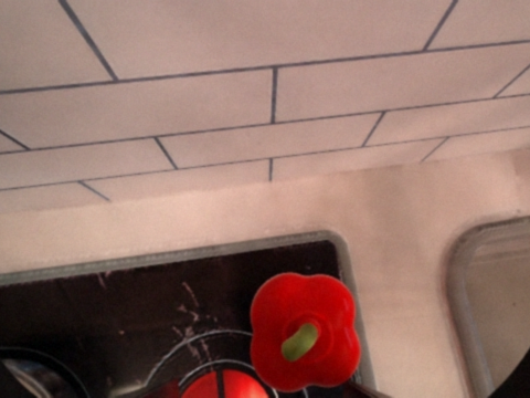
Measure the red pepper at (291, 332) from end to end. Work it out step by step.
Actual size ~ 4.2 cm
Opposite edges: (253, 332), (355, 332)
Size in pixels = 355 - 253 = 102 px
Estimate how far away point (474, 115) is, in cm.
16.7
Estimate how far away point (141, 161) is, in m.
0.162
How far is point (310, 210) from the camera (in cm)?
21.0
